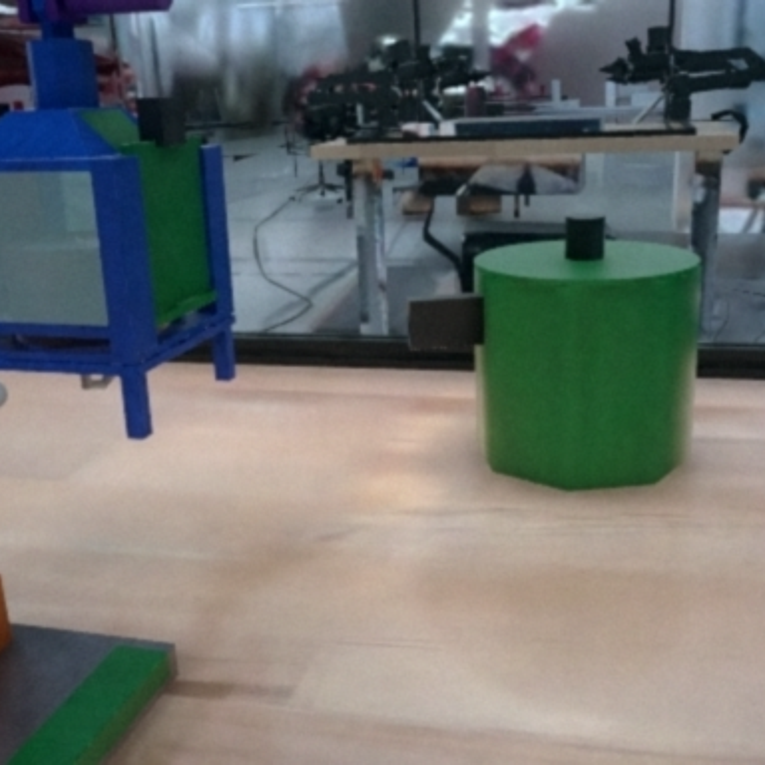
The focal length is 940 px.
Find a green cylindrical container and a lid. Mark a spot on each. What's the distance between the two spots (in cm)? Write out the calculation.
Green cylindrical container: pixel (620, 419), depth ≈ 42.3 cm
Lid: pixel (588, 254), depth ≈ 44.1 cm
Gap in the image plane ≈ 7.8 cm
Depth gap = 44.1 - 42.3 = 1.8 cm
Straight-line distance = √(gap in the image plane² + depth gap²) = √(7.8² + 1.8²) = 8.0 cm
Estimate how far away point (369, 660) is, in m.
0.312
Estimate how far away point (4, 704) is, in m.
0.275
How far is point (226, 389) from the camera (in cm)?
60.4
